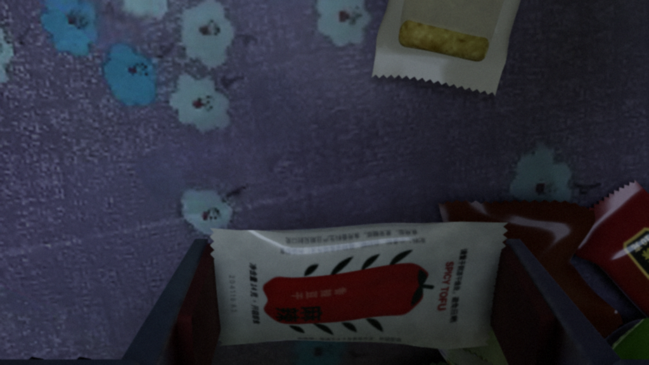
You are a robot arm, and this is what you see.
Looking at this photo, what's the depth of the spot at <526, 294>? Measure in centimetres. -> Approximately 16.2 centimetres.
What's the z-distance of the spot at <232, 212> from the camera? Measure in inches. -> Approximately 10.8 inches.
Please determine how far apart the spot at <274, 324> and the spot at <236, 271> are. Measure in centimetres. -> Approximately 1.9 centimetres.
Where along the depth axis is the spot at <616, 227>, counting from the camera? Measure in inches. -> Approximately 10.6 inches.
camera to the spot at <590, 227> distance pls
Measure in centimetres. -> Approximately 26.2 centimetres.
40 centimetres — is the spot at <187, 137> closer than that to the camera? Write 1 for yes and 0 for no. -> 1
